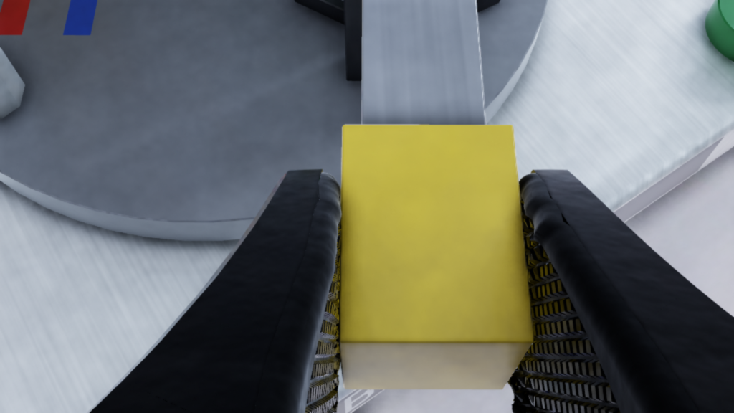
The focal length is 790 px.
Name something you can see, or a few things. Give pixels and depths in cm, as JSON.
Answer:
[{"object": "bar", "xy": [466, 296], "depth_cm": 7.4}]

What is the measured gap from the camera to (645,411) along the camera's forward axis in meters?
0.05

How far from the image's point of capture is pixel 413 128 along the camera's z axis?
0.08m

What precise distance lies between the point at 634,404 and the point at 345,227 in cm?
3.5

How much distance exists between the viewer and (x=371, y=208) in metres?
0.08

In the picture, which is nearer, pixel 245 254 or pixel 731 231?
pixel 245 254

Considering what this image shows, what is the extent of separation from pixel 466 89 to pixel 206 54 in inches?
3.69

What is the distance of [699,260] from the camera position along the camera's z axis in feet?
0.60

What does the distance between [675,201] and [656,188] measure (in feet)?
0.06

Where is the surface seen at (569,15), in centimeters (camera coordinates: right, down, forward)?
(4.8, -4.5, 18.7)

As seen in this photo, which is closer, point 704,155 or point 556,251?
point 556,251

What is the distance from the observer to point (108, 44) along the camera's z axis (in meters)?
0.17

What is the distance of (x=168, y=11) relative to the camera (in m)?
0.17

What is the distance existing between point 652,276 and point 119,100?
13.0 cm

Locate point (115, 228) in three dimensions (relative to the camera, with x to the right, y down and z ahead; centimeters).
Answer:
(-5.1, 0.4, 15.9)

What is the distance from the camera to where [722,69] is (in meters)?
0.18

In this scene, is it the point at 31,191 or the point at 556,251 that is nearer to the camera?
the point at 556,251

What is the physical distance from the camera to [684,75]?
0.588 feet
